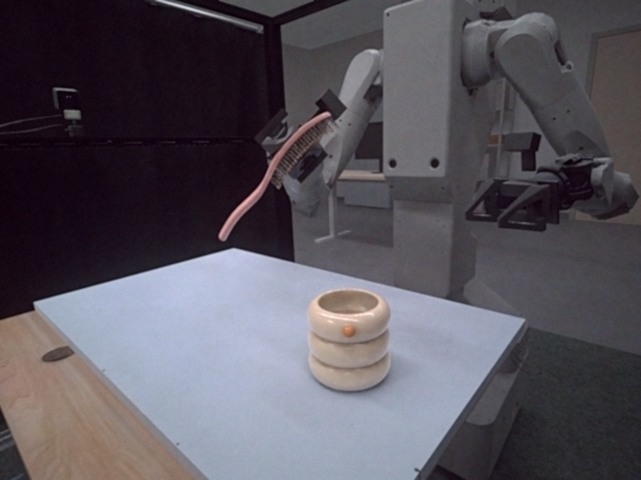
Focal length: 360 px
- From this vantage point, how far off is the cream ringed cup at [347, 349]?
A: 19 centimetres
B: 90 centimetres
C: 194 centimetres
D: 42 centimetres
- D: 42 centimetres
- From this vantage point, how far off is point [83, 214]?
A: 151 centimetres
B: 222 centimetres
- A: 151 centimetres
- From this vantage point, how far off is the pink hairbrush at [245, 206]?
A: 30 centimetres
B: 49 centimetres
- B: 49 centimetres
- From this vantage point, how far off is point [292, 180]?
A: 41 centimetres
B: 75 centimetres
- B: 75 centimetres
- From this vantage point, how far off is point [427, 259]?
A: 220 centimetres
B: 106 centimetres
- B: 106 centimetres
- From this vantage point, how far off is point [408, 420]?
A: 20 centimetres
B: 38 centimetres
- B: 38 centimetres
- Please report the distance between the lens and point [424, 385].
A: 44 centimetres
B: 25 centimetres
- A: 44 centimetres
